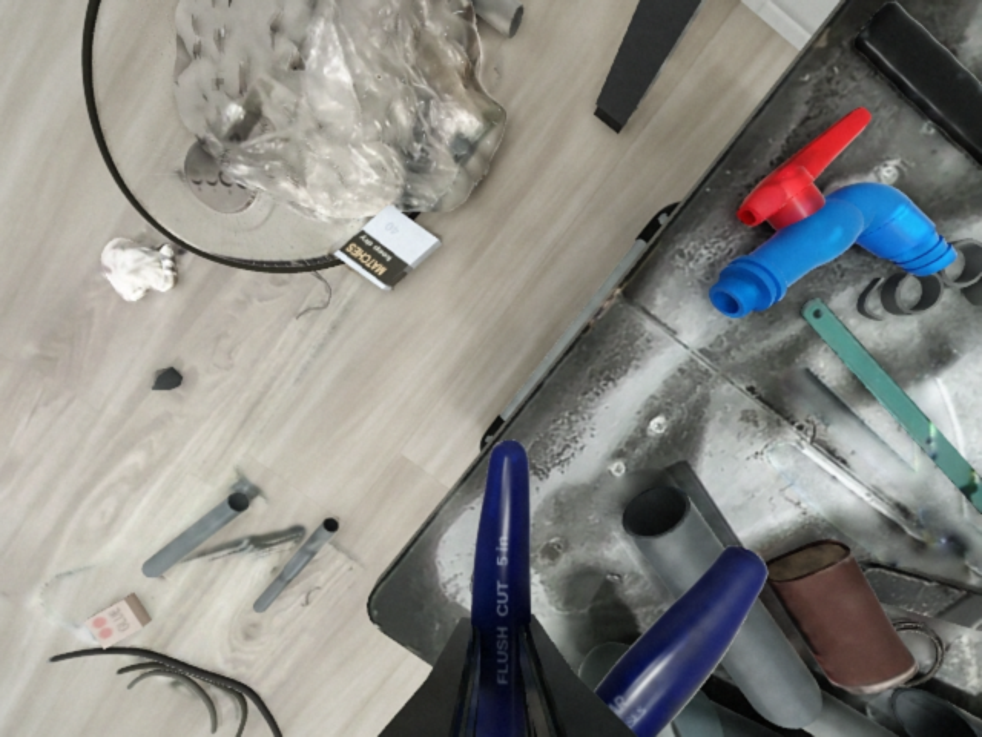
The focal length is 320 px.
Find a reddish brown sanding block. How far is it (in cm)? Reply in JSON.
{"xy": [815, 601], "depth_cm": 16.3}
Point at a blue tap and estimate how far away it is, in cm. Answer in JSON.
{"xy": [751, 275], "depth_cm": 13.9}
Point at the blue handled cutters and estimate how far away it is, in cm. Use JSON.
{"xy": [695, 614], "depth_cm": 9.2}
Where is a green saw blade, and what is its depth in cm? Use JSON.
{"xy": [892, 404], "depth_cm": 16.3}
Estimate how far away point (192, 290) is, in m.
0.43
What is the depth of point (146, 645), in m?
0.50
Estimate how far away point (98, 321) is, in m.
0.44
